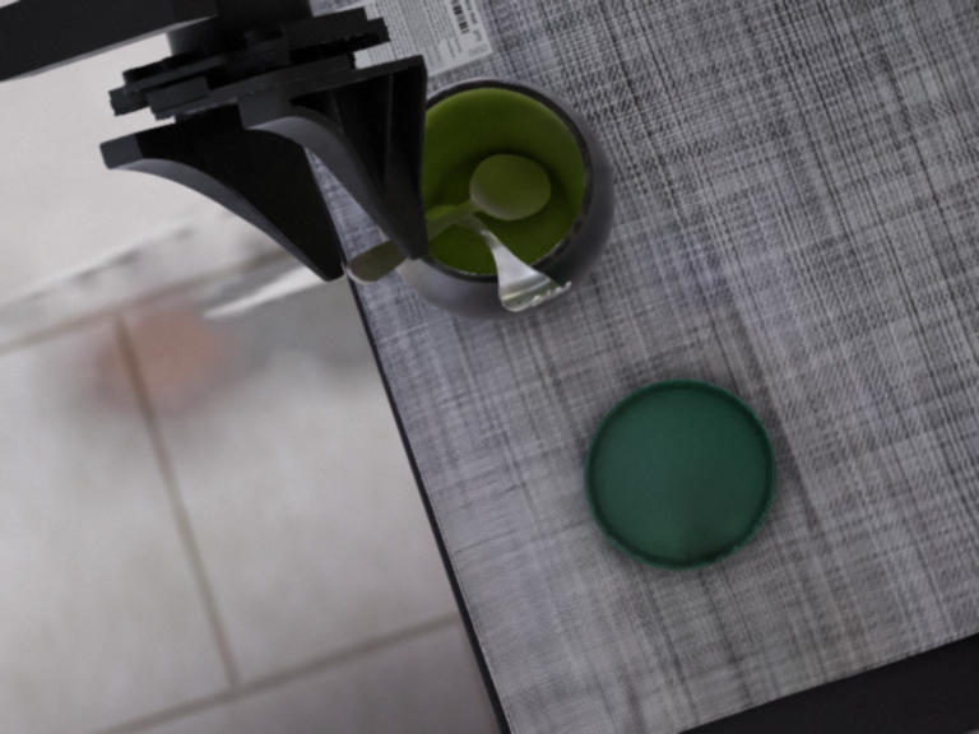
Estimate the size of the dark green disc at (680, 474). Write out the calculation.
Actual size ~ 8.8 cm
Endpoints: (583, 474), (776, 474)
Size in pixels = 776 - 583 = 193 px
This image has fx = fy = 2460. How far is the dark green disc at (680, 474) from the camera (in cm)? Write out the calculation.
Distance = focal length * actual size / size in pixels = 2460 * 8.8 / 193 = 112.2 cm
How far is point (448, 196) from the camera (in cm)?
113.0
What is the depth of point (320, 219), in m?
1.01
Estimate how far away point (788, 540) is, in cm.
112.0
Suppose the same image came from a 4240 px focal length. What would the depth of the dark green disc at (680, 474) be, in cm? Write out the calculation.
Distance = focal length * actual size / size in pixels = 4240 * 8.8 / 193 = 193.3 cm
